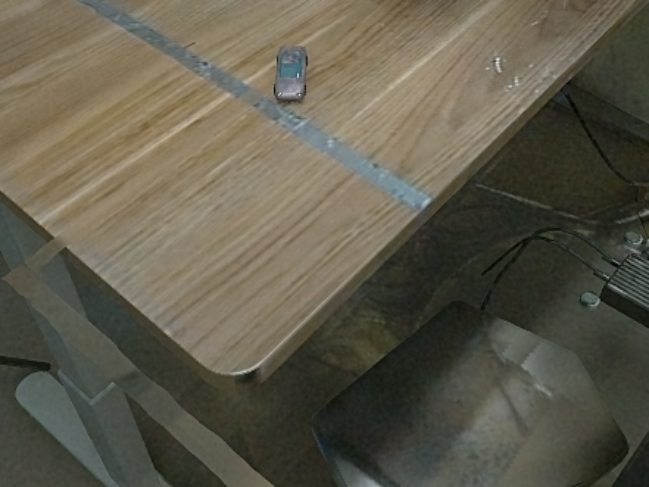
Of the two, the silver-grey bin seen at (490, 461) and the spot at pixel (529, 150), which one is farther back?
Answer: The spot at pixel (529, 150) is further.
Depth to the spot at pixel (557, 143), please.
Answer: It's about 190.2 cm away.
Is the spot at pixel (190, 268) further back in the scene than the small mauve toy car seen at (290, 58)?
Answer: no
Which is further into the scene, the spot at pixel (467, 43) or the spot at pixel (551, 333)?
Answer: It would be the spot at pixel (551, 333).
